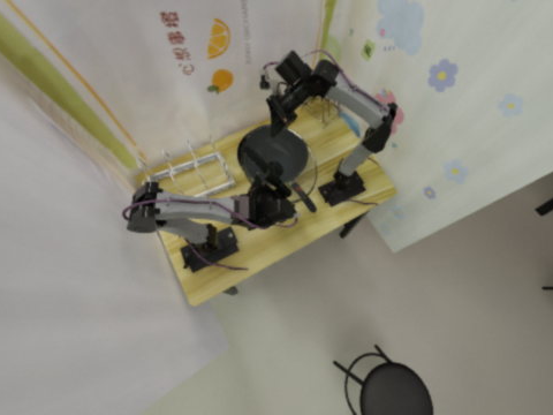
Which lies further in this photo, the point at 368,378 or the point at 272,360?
the point at 272,360

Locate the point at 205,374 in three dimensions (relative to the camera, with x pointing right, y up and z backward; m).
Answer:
(-0.405, -0.965, -1.468)

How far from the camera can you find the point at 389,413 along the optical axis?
3.260ft

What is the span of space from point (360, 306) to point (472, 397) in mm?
831

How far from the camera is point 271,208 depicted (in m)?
0.681

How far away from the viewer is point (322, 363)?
4.812ft

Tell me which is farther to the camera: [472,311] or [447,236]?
[447,236]

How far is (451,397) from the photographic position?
137.4cm

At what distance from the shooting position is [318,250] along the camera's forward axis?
1738mm

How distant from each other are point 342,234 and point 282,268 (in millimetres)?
485

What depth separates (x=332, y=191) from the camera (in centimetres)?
107.9

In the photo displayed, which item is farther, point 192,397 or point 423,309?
point 423,309

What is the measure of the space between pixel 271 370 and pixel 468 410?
3.933 ft

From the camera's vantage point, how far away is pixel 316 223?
104.0 centimetres

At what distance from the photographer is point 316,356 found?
1.482 m

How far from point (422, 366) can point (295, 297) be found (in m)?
0.891

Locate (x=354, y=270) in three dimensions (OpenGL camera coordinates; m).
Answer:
(0.551, -0.444, -1.679)

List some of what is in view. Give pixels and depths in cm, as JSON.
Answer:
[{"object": "white wire dish rack", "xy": [187, 165], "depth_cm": 113.2}]
